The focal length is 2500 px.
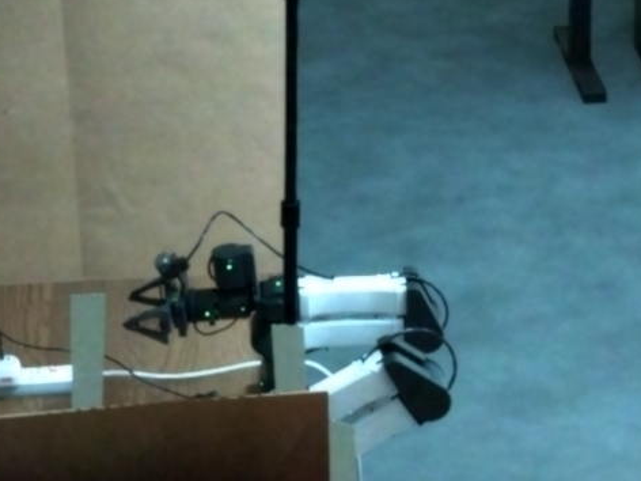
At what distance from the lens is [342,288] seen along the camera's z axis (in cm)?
419.4

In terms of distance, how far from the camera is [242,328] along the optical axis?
460.3 cm

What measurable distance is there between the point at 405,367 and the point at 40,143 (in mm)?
1235

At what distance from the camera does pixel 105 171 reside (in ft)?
15.423

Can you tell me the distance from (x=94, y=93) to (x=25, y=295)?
42.5 cm

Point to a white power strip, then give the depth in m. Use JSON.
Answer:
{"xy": [33, 385], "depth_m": 4.384}

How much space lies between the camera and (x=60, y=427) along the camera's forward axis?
3068 mm

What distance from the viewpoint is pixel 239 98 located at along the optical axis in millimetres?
4647

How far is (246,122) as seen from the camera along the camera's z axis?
15.323ft

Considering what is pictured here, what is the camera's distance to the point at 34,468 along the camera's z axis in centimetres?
309.1

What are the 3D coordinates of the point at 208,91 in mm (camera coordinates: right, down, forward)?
(-208, -276, 4637)

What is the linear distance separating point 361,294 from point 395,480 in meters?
1.418

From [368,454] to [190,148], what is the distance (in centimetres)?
121.5

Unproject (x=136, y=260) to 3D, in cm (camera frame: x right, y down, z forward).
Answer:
(-35.3, 3.8, 479.1)

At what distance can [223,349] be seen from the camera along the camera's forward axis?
14.848 ft
